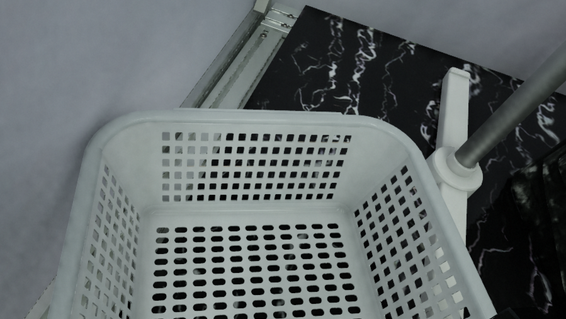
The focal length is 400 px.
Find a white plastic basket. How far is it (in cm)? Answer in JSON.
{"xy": [371, 150], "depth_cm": 36.2}
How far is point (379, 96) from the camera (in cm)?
53.7
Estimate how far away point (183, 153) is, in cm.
34.0
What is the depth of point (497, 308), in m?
0.365
